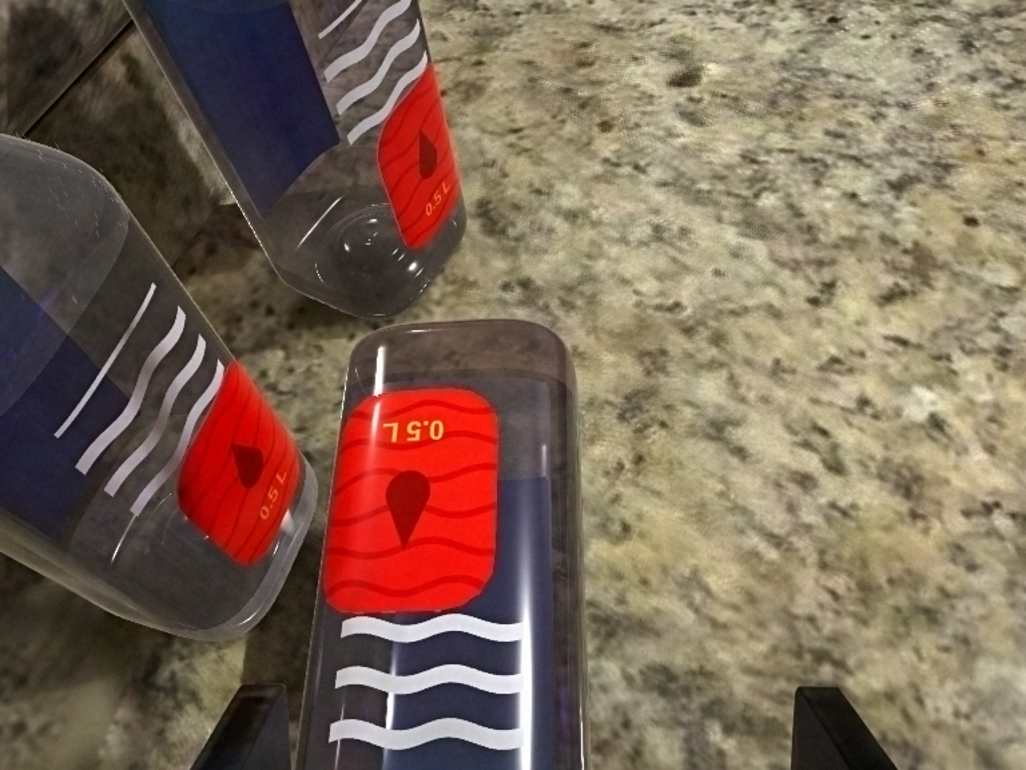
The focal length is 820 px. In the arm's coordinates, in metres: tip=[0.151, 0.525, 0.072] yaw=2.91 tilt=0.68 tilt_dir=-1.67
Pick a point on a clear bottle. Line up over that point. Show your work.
Clear bottle: pixel (421, 635)
Spot straight below the gripper: (539, 712)
Offset right in the picture ≈ -0.023 m
Offset up in the picture ≈ 0.015 m
Picture right, in the arm's axes = (cos(yaw), sin(yaw)) = (cos(2.91), sin(2.91)) = (-0.973, 0.230)
Picture up, in the arm's axes = (-sin(yaw), cos(yaw)) = (-0.230, -0.973)
Move = offset right × picture right + offset up × picture up = -0.023 × (-0.973, 0.230) + 0.015 × (-0.230, -0.973) = (0.019, -0.020) m
New position = tip + move = (0.151, 0.525) + (0.019, -0.020) = (0.170, 0.505) m
Distance to move = √(0.019² + (-0.020)²) = 0.028 m
Lined up to begin with (within 0.02 m)? 0.028 ≥ 0.02, so no
